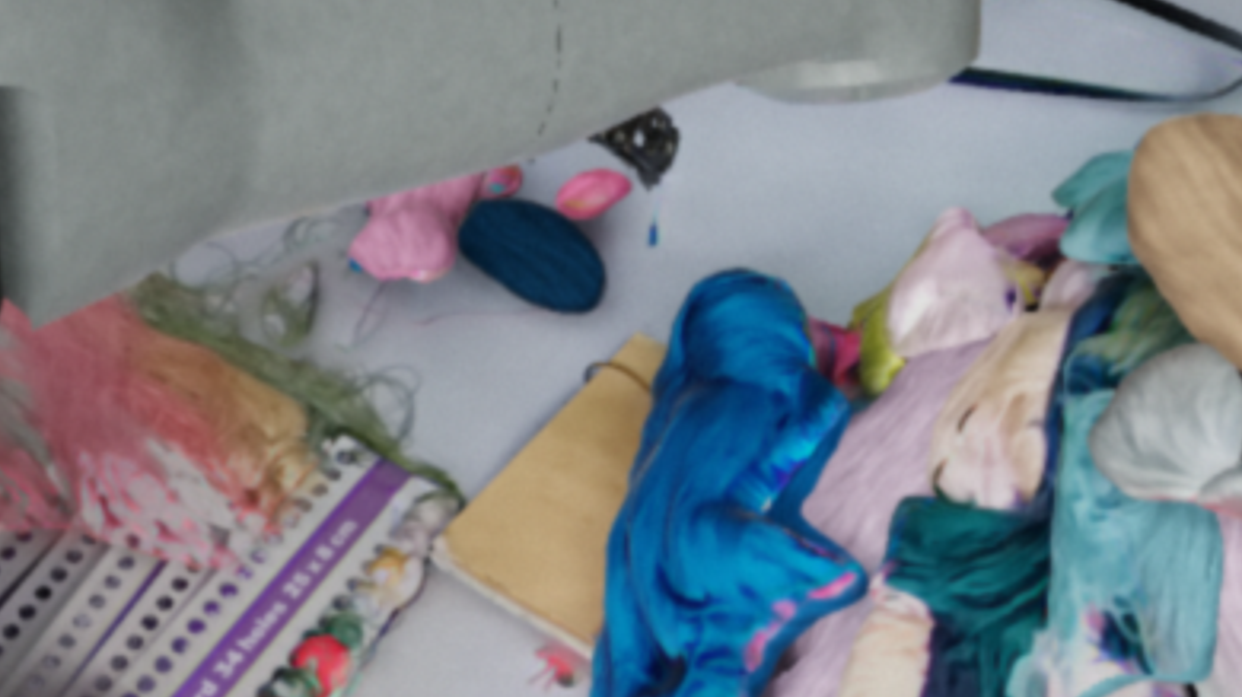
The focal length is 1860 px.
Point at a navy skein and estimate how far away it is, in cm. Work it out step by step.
Position in the image: (501, 249)
Edge pixels: (465, 218), (608, 289)
Apparent size = √((608 − 465)² + (289 − 218)²) = 160 px
True size ≈ 11.1 cm
Distance = focal length × true size ÷ apparent size = 1860 × 11.1 ÷ 160 = 129.0 cm
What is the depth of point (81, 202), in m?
0.395
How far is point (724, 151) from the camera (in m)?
1.334
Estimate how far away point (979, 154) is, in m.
1.340
